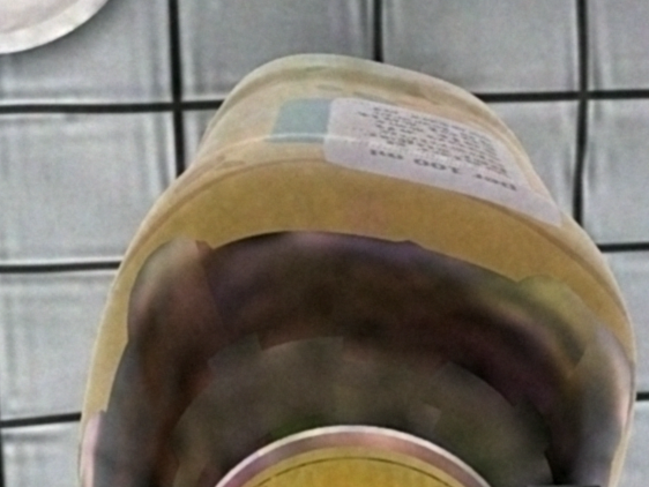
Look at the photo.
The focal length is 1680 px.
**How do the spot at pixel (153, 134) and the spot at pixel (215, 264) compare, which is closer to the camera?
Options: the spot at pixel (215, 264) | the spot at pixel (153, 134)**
the spot at pixel (215, 264)

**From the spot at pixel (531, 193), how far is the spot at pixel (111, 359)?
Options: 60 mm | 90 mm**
60 mm

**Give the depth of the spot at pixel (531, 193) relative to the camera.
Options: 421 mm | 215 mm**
215 mm

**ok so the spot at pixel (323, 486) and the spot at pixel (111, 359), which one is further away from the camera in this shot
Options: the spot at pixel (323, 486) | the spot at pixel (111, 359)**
the spot at pixel (111, 359)

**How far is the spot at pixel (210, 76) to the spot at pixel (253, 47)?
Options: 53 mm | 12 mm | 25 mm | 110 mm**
12 mm

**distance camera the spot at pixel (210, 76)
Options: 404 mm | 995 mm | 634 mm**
404 mm

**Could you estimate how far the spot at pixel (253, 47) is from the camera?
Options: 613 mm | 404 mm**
404 mm

